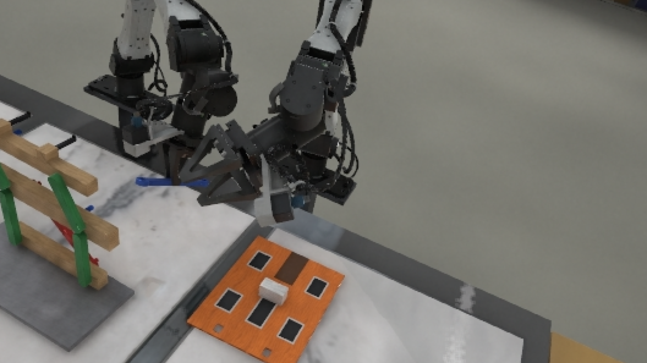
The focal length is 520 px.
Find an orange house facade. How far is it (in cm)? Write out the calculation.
Position in the image: (269, 296)
Edge pixels: (224, 277), (316, 326)
Apparent size = √((316 − 224)² + (326 − 277)²) = 104 px
Actual size ≈ 18.8 cm
Distance from the camera = focal length × actual size / apparent size = 520 × 18.8 / 104 = 94.0 cm
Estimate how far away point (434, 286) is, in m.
1.032
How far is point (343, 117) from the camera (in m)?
0.619
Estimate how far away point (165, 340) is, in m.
0.814
